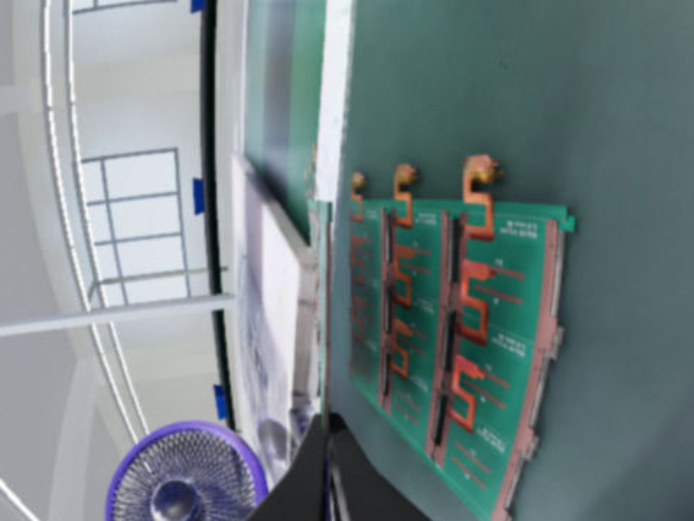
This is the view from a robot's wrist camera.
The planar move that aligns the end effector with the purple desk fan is 9.2 centimeters left and 14.9 centimeters down.
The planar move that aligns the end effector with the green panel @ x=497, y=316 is 5.5 centimeters right and 2.8 centimeters up.
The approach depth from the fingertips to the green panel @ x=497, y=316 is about 1.7 centimeters.
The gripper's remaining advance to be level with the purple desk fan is 5.9 centimeters.
